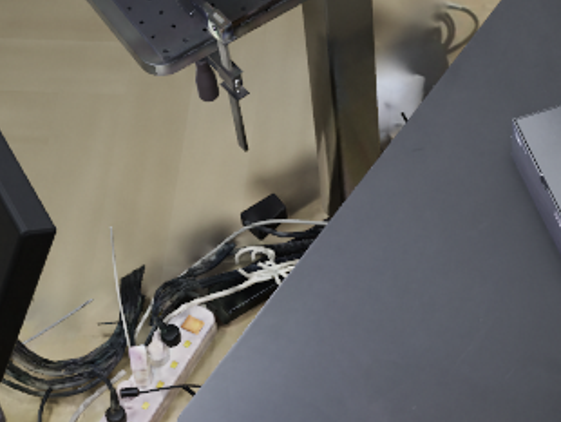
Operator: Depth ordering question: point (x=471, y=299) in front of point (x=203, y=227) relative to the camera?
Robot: yes
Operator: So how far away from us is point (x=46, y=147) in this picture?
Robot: 3.29 metres
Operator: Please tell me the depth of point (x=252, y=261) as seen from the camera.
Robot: 3.12 metres
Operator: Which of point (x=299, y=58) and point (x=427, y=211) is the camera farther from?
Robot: point (x=299, y=58)
